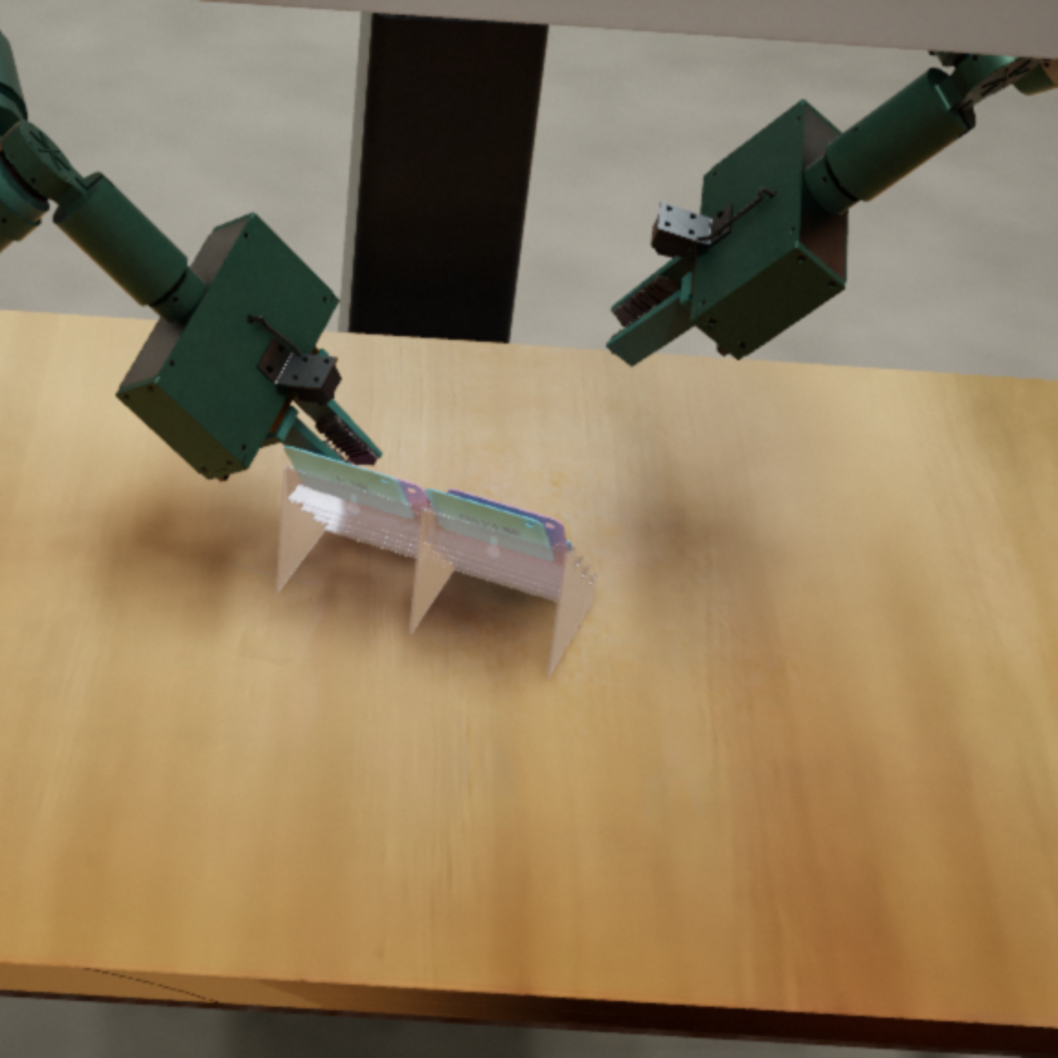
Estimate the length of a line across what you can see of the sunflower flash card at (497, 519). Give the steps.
Real span: about 8.1 cm
Edge pixels: (428, 499), (547, 534)
Span in the image = sqrt((547 - 428)^2 + (534 - 499)^2) = 124 px
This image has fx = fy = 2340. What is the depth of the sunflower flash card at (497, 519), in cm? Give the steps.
Distance = focal length * real span / span in the image = 2340 * 8.1 / 124 = 152.9 cm
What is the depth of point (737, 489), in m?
1.75
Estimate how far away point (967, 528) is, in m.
1.73
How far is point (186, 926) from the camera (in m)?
1.35
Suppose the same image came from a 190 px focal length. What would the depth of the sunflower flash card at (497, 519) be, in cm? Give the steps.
Distance = focal length * real span / span in the image = 190 * 8.1 / 124 = 12.4 cm
